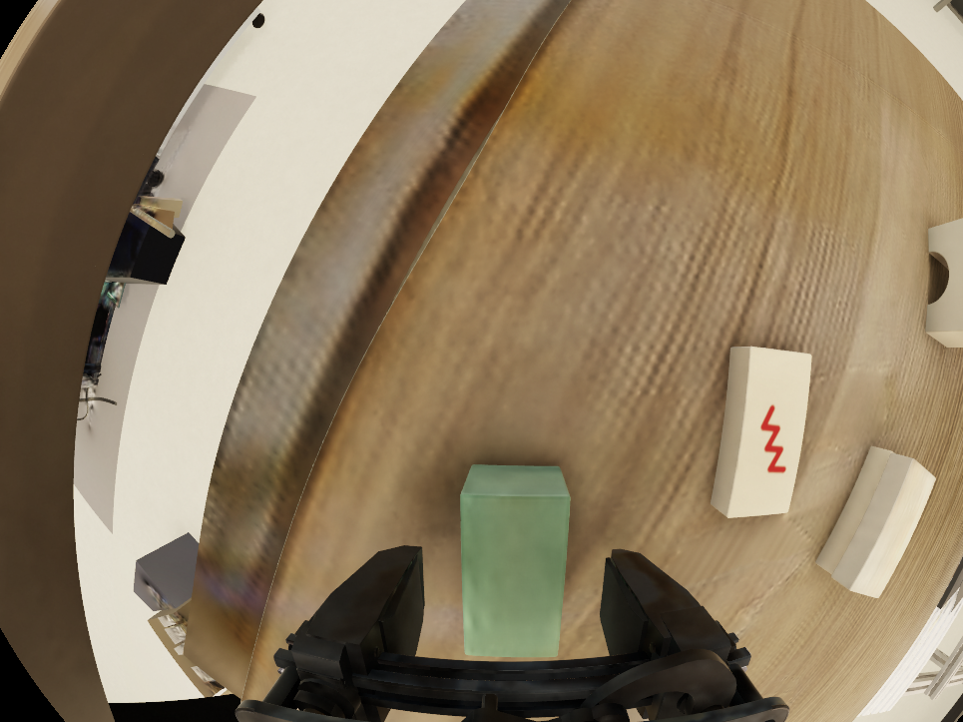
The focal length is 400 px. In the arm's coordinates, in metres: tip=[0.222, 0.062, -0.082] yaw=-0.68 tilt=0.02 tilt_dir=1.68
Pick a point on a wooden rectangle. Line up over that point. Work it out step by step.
Wooden rectangle: pixel (748, 470)
Going straight down, the gripper lands at: (513, 564)
Error right in the picture ≈ 0.080 m
Error up in the picture ≈ 0.026 m
Picture right, in the arm's axes = (cos(yaw), sin(yaw)) = (cos(-0.68), sin(-0.68)) = (0.778, -0.629)
Picture up, in the arm's axes = (-sin(yaw), cos(yaw)) = (0.629, 0.778)
Move = error right × picture right + error up × picture up = 0.080 × (0.778, -0.629) + 0.026 × (0.629, 0.778) = (0.079, -0.030) m
New position = tip + move = (0.222, 0.062) + (0.079, -0.030) = (0.301, 0.032) m
Distance to move = √(0.079² + (-0.030)²) = 0.085 m
Lined up to begin with (within 0.02 m)? 0.085 ≥ 0.02, so no
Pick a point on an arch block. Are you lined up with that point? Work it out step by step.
Arch block: pixel (950, 320)
Going straight down, the gripper lands at: (513, 564)
Error right in the picture ≈ 0.216 m
Error up in the picture ≈ 0.082 m
Picture right, in the arm's axes = (cos(yaw), sin(yaw)) = (cos(-0.68), sin(-0.68)) = (0.778, -0.629)
Picture up, in the arm's axes = (-sin(yaw), cos(yaw)) = (0.629, 0.778)
Move = error right × picture right + error up × picture up = 0.216 × (0.778, -0.629) + 0.082 × (0.629, 0.778) = (0.220, -0.072) m
New position = tip + move = (0.222, 0.062) + (0.220, -0.072) = (0.442, -0.010) m
Distance to move = √(0.220² + (-0.072)²) = 0.231 m
Lined up (within 0.02 m)? 0.231 ≥ 0.02, so no
